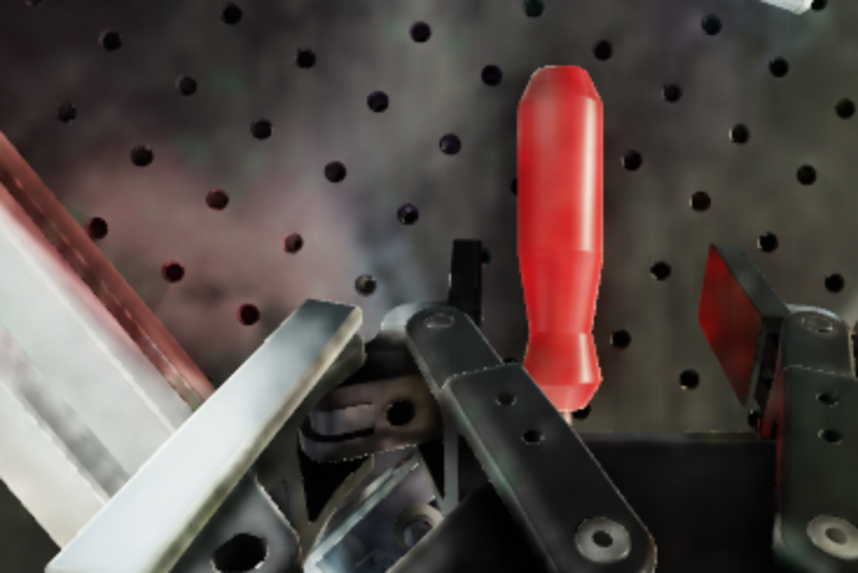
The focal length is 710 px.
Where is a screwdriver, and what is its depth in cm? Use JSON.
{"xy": [578, 204], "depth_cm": 19.5}
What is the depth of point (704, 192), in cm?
22.4
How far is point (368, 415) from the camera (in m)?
0.121
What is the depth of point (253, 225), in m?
0.213
